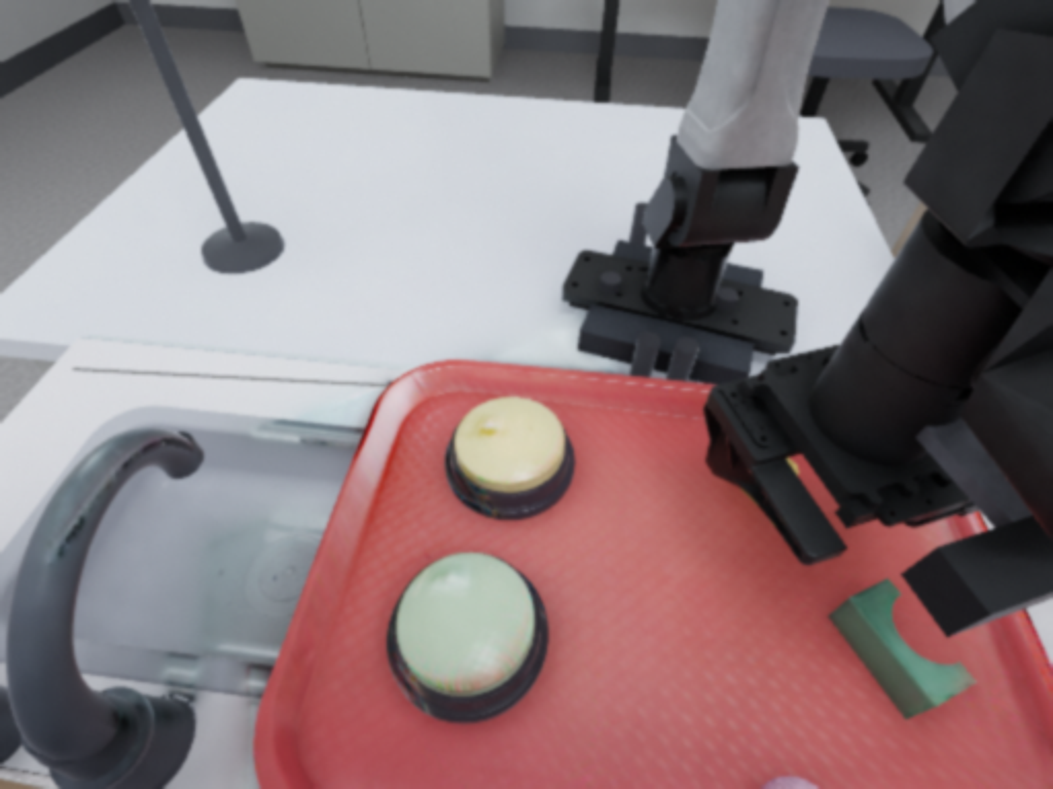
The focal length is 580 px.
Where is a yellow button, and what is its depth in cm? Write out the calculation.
Pixel: (519, 448)
Endpoints: (444, 458), (575, 458)
Span in pixels = 575 - 444 = 131 px
Actual span ≈ 9.0 cm
Depth = focal length · actual span / span in pixels = 580 · 9.0 / 131 = 39.8 cm
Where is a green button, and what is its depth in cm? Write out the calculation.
Pixel: (484, 637)
Endpoints: (407, 699), (527, 579)
Span in pixels = √((527 - 407)² + (699 - 579)²) = 170 px
Actual span ≈ 8.6 cm
Depth = focal length · actual span / span in pixels = 580 · 8.6 / 170 = 29.3 cm
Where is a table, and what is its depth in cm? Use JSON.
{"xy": [192, 379], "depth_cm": 45.8}
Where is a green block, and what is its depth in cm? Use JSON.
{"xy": [895, 674], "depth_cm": 30.0}
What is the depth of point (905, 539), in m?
0.371
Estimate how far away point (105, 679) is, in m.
0.315
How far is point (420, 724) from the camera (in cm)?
29.8
